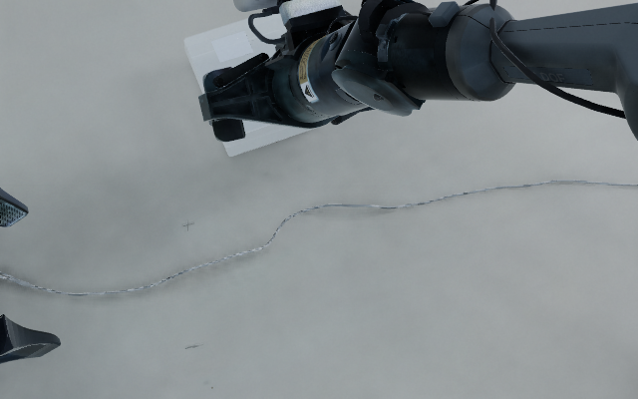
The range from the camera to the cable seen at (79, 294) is 35.3 in.
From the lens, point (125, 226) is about 36.6 in away.
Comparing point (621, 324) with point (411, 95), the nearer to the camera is point (411, 95).
